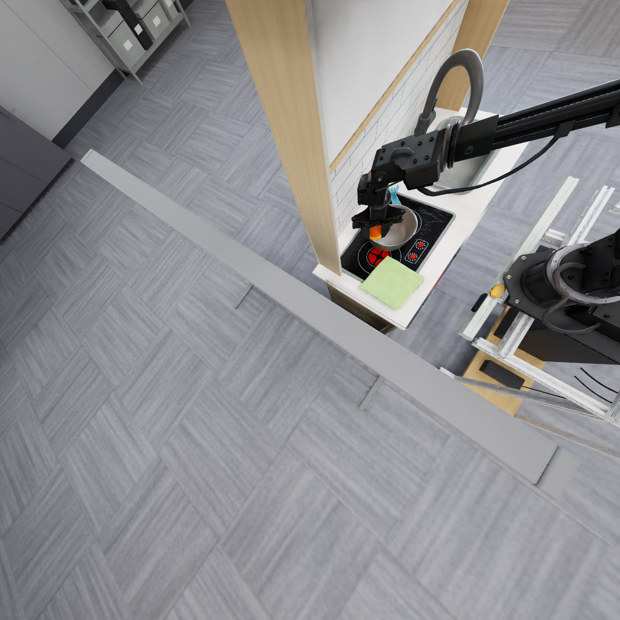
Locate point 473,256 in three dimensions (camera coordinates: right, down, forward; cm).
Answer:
(92.9, -30.5, 103.4)

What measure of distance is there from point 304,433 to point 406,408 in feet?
1.856

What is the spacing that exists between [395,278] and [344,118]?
33.5 cm

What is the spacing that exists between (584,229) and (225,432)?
161.6 cm

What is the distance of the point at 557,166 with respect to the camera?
104.5 cm

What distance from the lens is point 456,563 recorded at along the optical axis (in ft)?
2.549

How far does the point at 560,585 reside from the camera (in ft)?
2.313

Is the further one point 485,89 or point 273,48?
point 485,89

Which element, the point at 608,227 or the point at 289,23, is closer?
the point at 289,23

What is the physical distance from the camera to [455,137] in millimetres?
198

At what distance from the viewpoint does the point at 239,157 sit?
5.323ft

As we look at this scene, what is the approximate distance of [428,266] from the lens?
455 millimetres

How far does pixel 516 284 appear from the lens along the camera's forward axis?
1.287 ft

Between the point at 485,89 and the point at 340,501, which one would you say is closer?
the point at 340,501

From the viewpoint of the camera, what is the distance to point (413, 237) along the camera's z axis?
1.560 ft

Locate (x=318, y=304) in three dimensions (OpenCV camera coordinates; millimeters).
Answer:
(11, -8, 248)

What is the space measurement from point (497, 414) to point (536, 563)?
1286 millimetres

